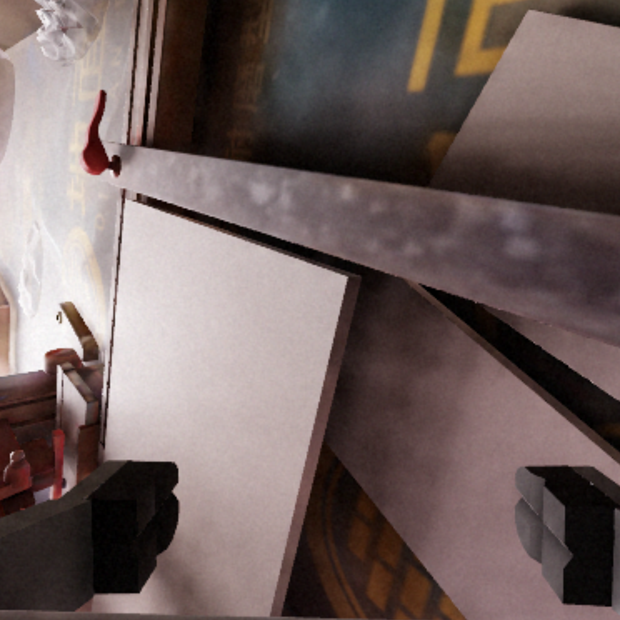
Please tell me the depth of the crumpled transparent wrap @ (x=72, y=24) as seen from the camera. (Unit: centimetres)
40.8 centimeters
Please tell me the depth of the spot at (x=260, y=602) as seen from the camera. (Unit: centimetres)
19.8 centimeters
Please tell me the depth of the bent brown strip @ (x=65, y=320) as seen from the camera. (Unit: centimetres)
49.9 centimeters
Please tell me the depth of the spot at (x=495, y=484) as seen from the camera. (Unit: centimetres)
14.9 centimeters
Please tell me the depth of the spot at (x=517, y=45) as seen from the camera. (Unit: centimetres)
13.4 centimeters
